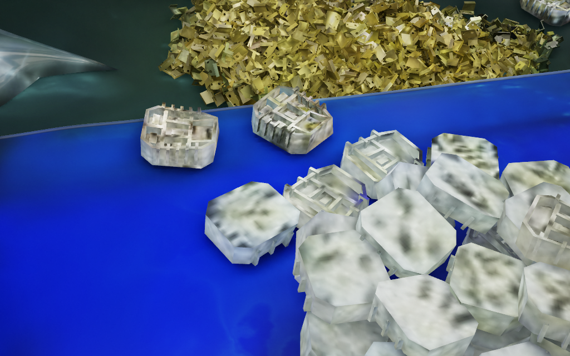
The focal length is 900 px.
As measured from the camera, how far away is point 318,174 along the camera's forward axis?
0.54 meters

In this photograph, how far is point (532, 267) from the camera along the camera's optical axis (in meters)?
0.45

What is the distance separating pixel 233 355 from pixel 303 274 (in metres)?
0.06

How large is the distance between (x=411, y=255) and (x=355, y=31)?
0.910ft

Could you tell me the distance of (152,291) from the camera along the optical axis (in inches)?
18.89

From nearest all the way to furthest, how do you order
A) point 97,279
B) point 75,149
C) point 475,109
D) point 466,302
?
point 466,302 < point 97,279 < point 75,149 < point 475,109

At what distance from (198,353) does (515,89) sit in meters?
0.32

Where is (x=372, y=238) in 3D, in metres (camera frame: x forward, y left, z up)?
(0.463, -0.045, -0.031)

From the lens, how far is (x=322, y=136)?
57.5cm

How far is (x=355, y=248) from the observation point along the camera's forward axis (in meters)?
0.46

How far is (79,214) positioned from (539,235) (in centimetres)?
25.5

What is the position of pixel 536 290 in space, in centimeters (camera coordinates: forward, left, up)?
(43.2, -12.2, -5.4)

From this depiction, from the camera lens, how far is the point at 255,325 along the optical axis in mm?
470

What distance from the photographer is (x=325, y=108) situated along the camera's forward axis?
586 mm

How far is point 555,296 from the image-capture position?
0.43 meters

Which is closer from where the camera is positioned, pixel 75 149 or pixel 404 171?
pixel 404 171

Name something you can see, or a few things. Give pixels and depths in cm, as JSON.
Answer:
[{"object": "whitish octagonal block", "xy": [229, 218], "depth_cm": 50.1}]

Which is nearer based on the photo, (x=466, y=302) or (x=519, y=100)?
(x=466, y=302)
